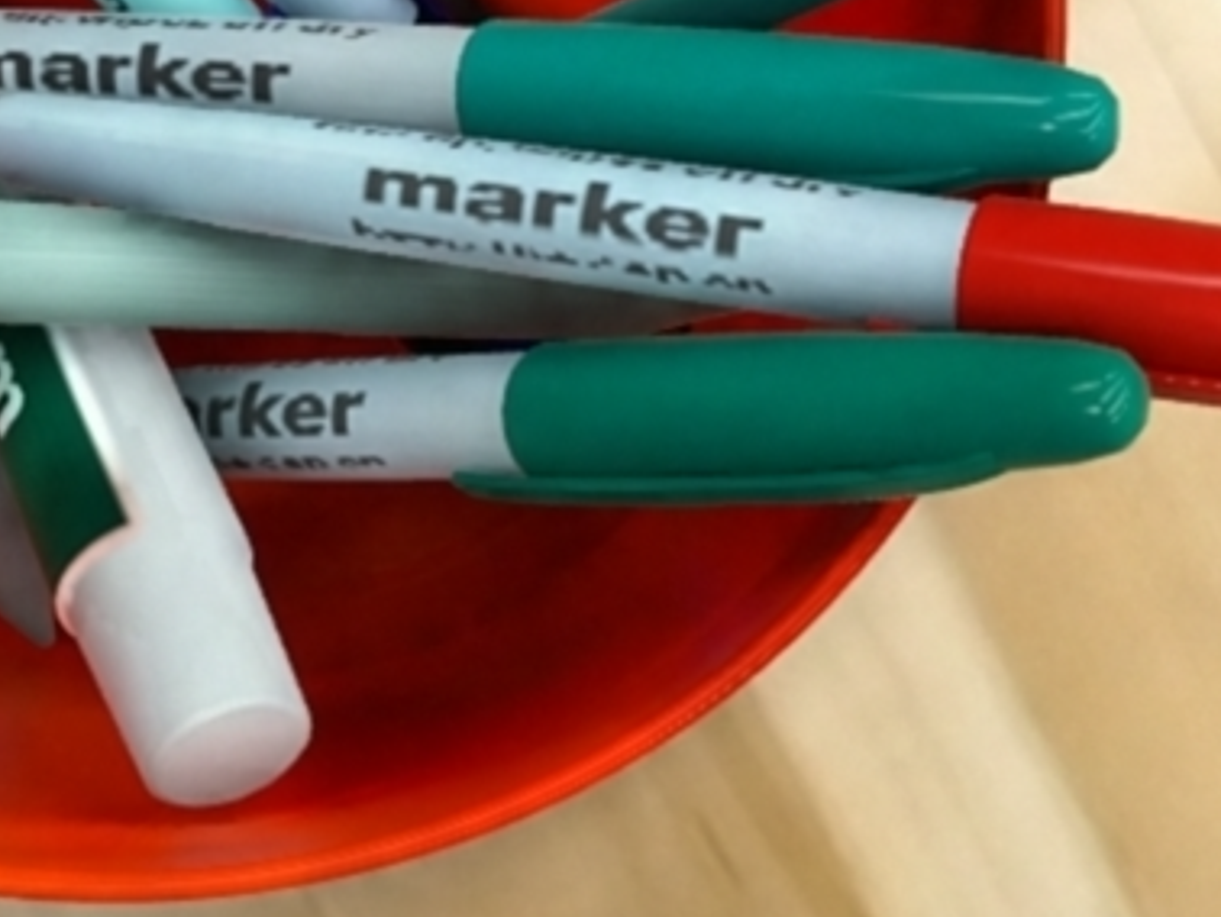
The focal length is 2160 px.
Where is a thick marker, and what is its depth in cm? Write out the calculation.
Pixel: (143, 466)
Opposite edges: (45, 579), (231, 506)
Apparent size = √((231 − 45)² + (579 − 506)²) = 200 px
Actual size ≈ 1.5 cm
Depth = focal length × actual size / apparent size = 2160 × 1.5 / 200 = 16.2 cm
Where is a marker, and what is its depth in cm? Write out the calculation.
Pixel: (641, 237)
Opposite edges: (461, 264), (478, 139)
Apparent size = √((478 − 461)² + (264 − 139)²) = 126 px
Actual size ≈ 1.0 cm
Depth = focal length × actual size / apparent size = 2160 × 1.0 / 126 = 17.1 cm
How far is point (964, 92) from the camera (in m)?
0.163
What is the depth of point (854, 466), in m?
0.159
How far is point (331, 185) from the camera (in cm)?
17.3
